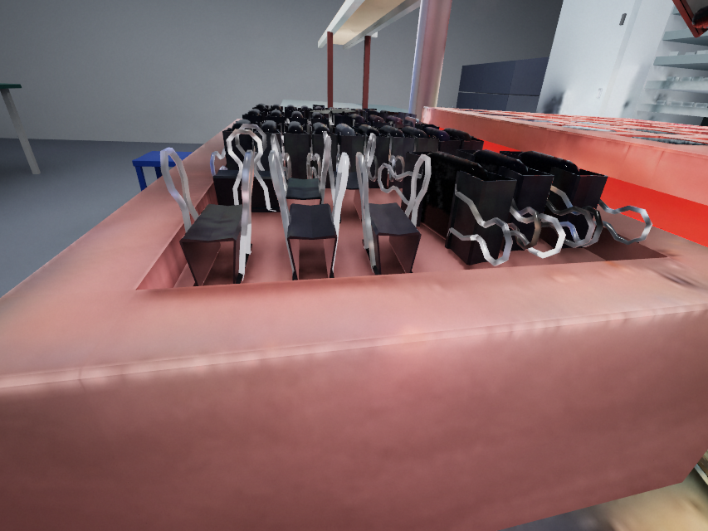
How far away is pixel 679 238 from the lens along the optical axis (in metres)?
0.131

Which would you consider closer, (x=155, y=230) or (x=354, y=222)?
(x=155, y=230)

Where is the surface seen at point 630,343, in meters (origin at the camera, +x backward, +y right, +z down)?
(-0.088, 0.075, 0.021)

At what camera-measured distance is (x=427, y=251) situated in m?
0.141

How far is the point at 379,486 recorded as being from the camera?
3.79 inches

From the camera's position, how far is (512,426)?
3.74 inches

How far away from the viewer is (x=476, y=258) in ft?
0.423

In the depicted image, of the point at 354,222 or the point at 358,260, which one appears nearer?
the point at 358,260

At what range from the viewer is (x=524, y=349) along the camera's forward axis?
8.1 cm

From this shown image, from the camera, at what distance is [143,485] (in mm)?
79

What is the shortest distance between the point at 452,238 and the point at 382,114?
252 mm

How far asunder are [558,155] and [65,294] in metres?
0.279

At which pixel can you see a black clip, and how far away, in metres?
(472,238), 0.121 metres

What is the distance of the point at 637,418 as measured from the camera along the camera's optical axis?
107 millimetres

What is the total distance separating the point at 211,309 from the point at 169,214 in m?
0.072

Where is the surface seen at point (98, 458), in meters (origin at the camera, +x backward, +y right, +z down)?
(-0.073, -0.051, 0.039)

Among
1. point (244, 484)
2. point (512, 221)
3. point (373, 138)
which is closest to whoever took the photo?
point (244, 484)

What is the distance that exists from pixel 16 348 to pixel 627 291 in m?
0.143
